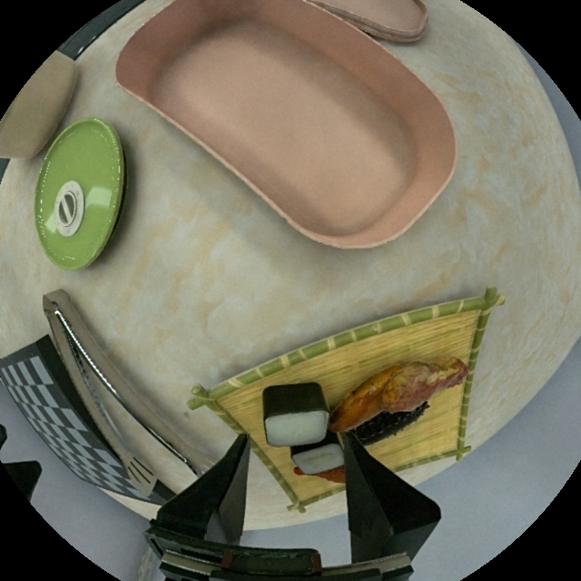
The meat at (x=408, y=393) lies at roughly 118 millimetres from the camera.
The pink lunch box at (x=346, y=130) lies at roughly 111 millimetres from the camera.
Measured point to point, the pink lunch box at (x=346, y=130) and the green round disc at (x=73, y=177) are 195 millimetres apart.
